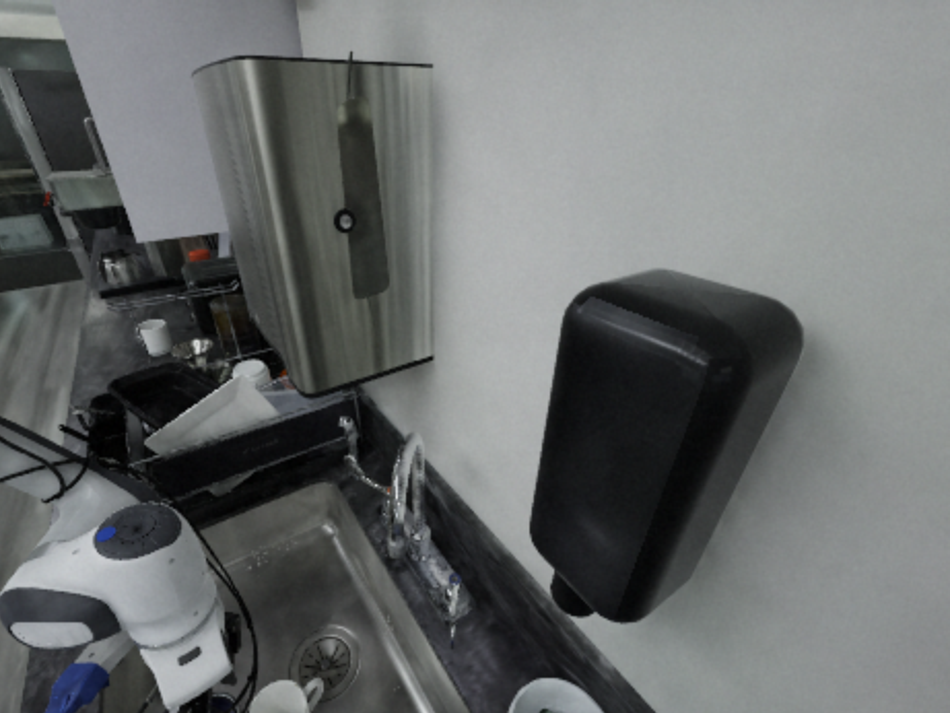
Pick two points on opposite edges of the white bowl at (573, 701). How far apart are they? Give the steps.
Actual size ~ 10.6 cm
Edges: (509, 709), (601, 709)
Size in pixels = 601 - 509 = 92 px
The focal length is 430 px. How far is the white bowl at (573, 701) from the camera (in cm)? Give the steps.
Depth = focal length * actual size / size in pixels = 430 * 10.6 / 92 = 49.5 cm
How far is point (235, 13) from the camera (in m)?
0.674
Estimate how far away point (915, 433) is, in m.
0.226
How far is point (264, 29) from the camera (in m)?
0.702
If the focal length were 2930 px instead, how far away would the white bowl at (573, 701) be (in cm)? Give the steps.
Depth = focal length * actual size / size in pixels = 2930 * 10.6 / 92 = 337.6 cm
